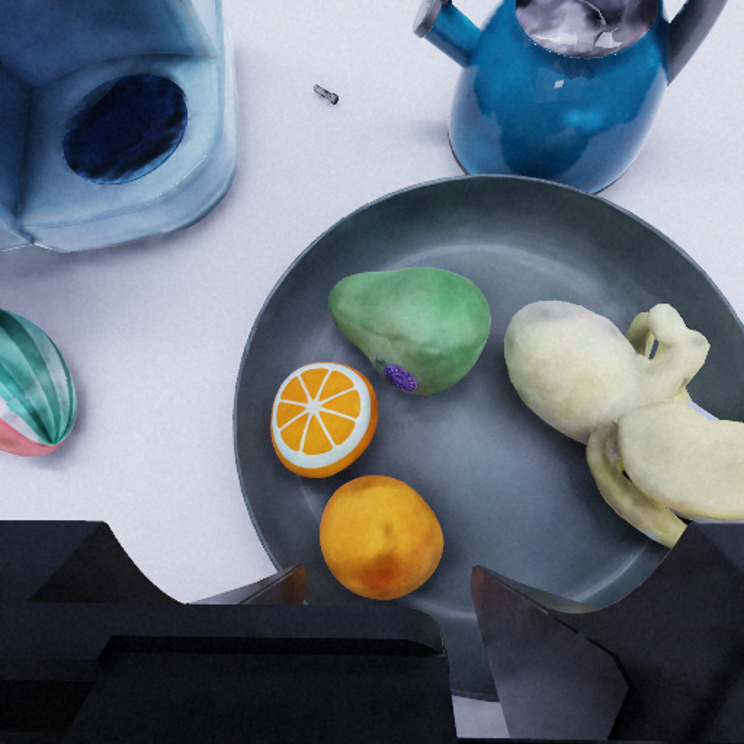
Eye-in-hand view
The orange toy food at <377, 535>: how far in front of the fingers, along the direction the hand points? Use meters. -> 0.021 meters
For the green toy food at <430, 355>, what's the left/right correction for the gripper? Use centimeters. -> right 1.9 centimeters
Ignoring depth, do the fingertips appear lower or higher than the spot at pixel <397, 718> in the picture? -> higher
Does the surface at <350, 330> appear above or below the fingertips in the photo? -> above
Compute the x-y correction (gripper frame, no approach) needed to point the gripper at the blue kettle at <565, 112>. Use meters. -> right 0.089 meters / up 0.164 meters
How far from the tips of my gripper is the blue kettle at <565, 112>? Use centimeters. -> 23.2 centimeters
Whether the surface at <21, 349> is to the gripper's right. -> no
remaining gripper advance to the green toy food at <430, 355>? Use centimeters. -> 6.3 centimeters
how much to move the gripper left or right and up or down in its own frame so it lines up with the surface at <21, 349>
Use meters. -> left 0.205 meters / up 0.047 meters
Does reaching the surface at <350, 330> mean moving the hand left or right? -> left
